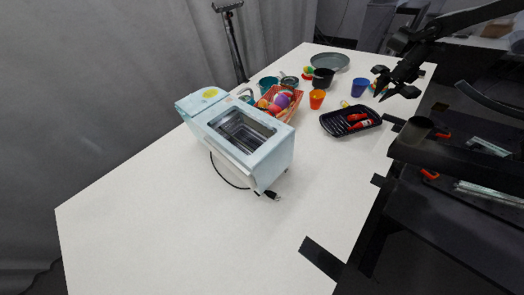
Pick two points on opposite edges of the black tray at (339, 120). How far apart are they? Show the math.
True span ≈ 25.8 cm
Edges: (323, 127), (376, 112)
Span in the image = √((376 - 323)² + (127 - 112)²) = 55 px
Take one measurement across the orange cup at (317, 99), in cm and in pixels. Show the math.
True span ≈ 10.1 cm
Edges: (317, 89), (317, 109)
Span in the image = 109 - 89 = 20 px
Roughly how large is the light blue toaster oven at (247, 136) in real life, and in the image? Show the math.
True span ≈ 47.2 cm
Edges: (195, 91), (285, 169)
Span in the image = √((285 - 195)² + (169 - 91)²) = 119 px
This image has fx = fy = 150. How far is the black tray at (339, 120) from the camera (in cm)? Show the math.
Distance from the camera = focal length · true span / span in the image = 150 · 25.8 / 55 = 70.4 cm
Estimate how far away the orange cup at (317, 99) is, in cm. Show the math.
Distance from the camera = focal length · true span / span in the image = 150 · 10.1 / 20 = 75.8 cm
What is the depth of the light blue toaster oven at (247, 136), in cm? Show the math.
Distance from the camera = focal length · true span / span in the image = 150 · 47.2 / 119 = 59.5 cm
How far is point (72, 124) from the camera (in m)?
0.88
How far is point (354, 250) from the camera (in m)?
1.01
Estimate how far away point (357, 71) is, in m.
0.97
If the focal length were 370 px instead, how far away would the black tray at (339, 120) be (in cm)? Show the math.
Distance from the camera = focal length · true span / span in the image = 370 · 25.8 / 55 = 173.6 cm
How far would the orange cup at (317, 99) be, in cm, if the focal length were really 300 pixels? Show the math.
Distance from the camera = focal length · true span / span in the image = 300 · 10.1 / 20 = 151.5 cm
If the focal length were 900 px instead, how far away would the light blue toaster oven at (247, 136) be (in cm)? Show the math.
Distance from the camera = focal length · true span / span in the image = 900 · 47.2 / 119 = 357.0 cm
